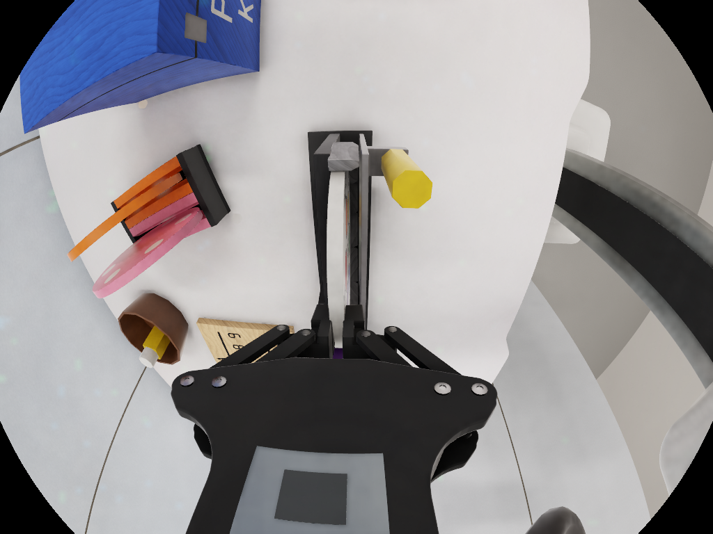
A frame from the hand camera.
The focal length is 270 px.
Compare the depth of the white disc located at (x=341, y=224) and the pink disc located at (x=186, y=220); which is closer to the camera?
white disc
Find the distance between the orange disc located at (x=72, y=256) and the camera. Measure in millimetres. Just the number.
95
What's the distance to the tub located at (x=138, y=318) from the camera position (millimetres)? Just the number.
267
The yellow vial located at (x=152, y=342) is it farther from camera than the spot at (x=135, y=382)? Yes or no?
no
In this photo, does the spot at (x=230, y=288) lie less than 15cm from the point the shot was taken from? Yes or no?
no
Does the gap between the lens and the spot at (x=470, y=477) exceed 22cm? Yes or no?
yes
